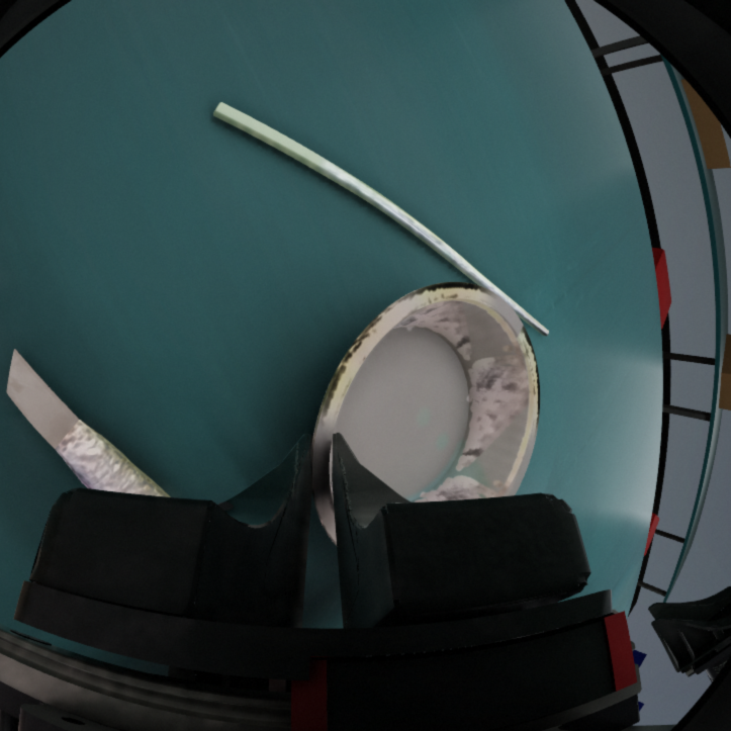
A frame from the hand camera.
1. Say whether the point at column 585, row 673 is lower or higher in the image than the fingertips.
lower
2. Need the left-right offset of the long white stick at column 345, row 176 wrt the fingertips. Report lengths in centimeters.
right 1.1
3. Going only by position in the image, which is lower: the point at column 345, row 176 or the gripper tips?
the gripper tips
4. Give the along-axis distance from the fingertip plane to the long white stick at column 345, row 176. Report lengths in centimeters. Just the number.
10.2
